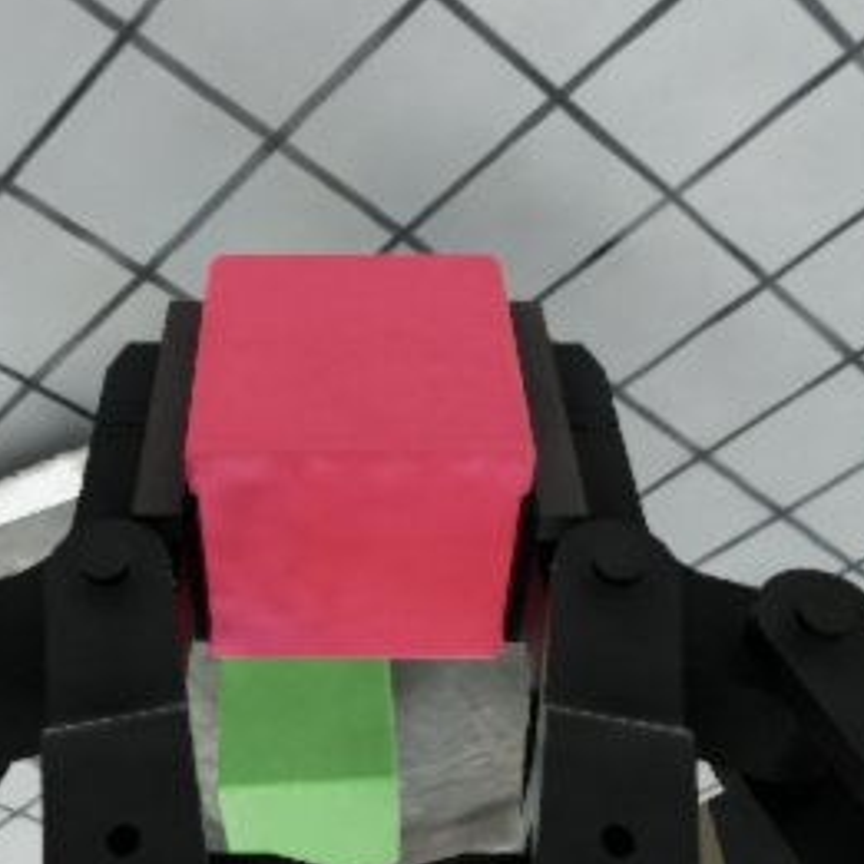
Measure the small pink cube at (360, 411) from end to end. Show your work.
True size ~ 4.8 cm
Opposite edges: (360, 255), (360, 658)
Size in the image = 658 - 255 = 403 px
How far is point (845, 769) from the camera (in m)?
0.103
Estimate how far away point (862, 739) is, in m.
0.102
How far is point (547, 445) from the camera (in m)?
0.130
